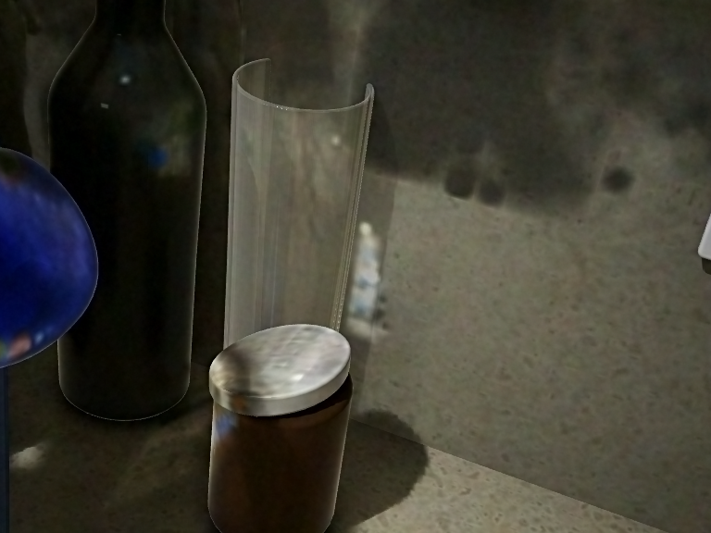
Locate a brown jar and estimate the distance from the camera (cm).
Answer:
(297, 459), 43.1 cm

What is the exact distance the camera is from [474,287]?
48.8 cm

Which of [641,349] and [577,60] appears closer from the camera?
[577,60]

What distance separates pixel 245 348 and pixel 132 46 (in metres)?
0.14

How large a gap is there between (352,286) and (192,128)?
12.4cm

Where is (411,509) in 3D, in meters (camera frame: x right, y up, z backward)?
(0.029, -0.126, -0.502)

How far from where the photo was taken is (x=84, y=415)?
1.724ft

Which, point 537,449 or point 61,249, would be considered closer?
point 61,249

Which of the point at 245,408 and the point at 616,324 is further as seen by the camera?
the point at 616,324

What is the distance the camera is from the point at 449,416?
53.0cm

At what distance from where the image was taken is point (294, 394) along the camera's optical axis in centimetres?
41.3

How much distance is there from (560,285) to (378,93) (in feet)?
0.42

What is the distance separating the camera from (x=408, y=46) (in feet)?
1.45

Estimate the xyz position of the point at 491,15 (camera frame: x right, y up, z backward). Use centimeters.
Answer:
(5.9, 10.9, -42.3)

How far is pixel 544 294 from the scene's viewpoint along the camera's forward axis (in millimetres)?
476

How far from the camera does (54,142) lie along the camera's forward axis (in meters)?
0.45

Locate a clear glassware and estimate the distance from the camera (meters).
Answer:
(286, 204), 0.445 meters

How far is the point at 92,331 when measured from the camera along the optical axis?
1.611ft

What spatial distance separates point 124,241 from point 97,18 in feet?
0.34
